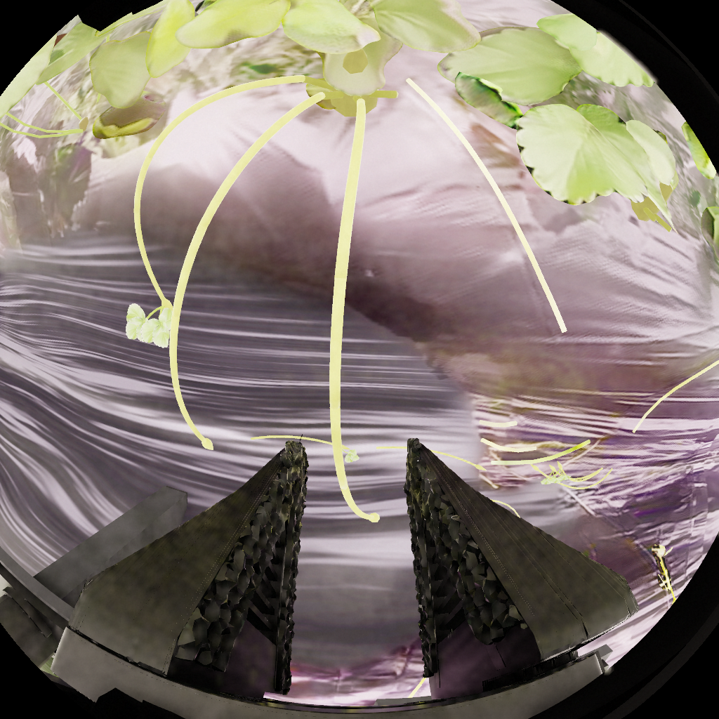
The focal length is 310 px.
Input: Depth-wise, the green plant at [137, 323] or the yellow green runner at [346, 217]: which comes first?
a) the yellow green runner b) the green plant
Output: a
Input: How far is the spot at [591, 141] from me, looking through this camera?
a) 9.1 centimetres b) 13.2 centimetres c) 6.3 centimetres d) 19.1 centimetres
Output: a
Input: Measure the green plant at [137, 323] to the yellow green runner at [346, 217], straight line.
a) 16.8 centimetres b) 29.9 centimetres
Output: a
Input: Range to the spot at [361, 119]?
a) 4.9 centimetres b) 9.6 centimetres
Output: b
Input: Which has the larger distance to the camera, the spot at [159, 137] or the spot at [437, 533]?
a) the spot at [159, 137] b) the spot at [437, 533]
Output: a
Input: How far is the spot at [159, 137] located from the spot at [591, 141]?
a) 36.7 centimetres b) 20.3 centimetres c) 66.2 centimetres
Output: b
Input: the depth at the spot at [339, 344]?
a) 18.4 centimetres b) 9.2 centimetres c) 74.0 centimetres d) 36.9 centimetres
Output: b
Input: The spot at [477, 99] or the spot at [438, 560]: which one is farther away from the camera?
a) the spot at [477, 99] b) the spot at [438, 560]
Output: a
